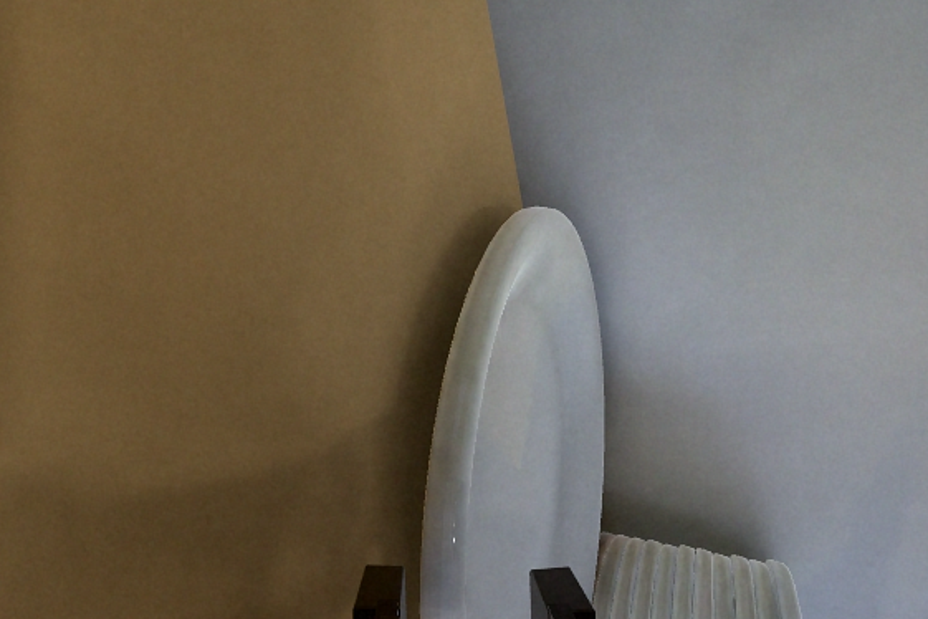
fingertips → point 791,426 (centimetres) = 24
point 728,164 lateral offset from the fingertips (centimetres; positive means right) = +11
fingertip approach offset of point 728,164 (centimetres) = 11
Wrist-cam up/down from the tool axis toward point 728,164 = up
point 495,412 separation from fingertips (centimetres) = 8
